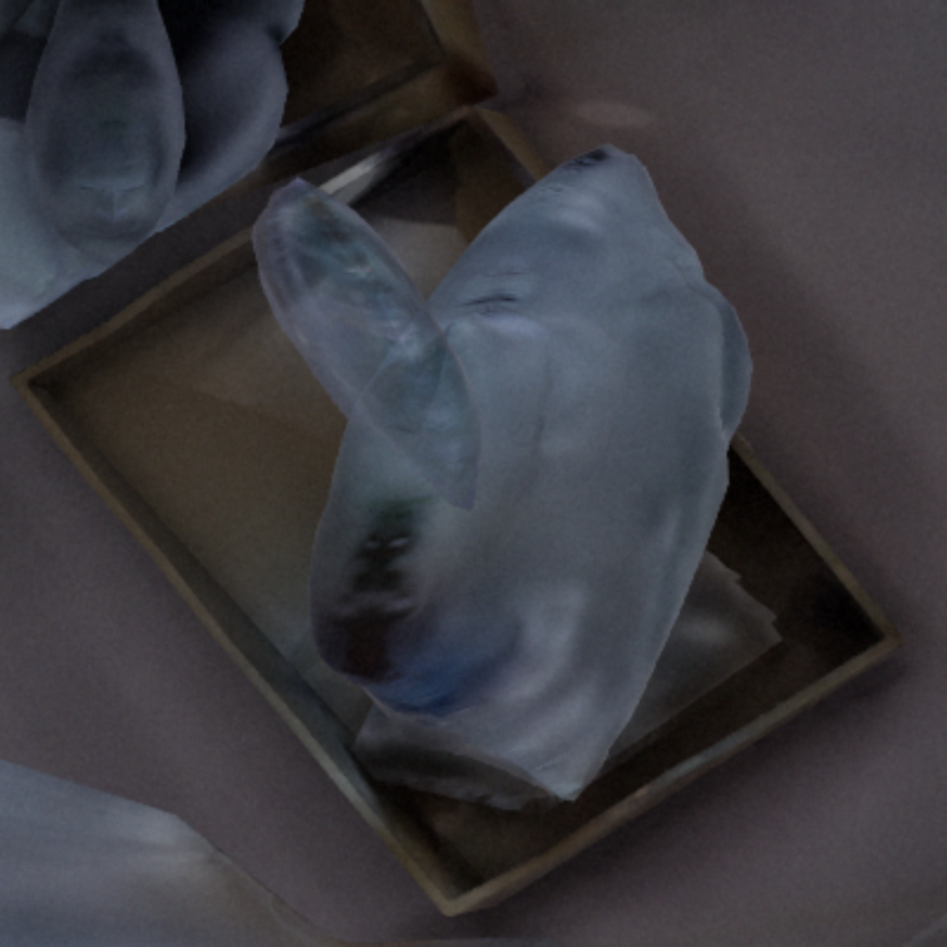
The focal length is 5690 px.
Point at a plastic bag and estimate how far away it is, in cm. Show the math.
Location: (574, 481)
Opposite edges: (490, 220), (575, 797)
Span in the image = sqrt((575 - 490)^2 + (797 - 220)^2) = 583 px
Actual span: about 17.5 cm
Depth = focal length * actual span / span in the image = 5690 * 17.5 / 583 = 170.8 cm
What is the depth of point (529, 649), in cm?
166.0
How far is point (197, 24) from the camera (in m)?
1.76
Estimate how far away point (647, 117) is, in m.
1.83
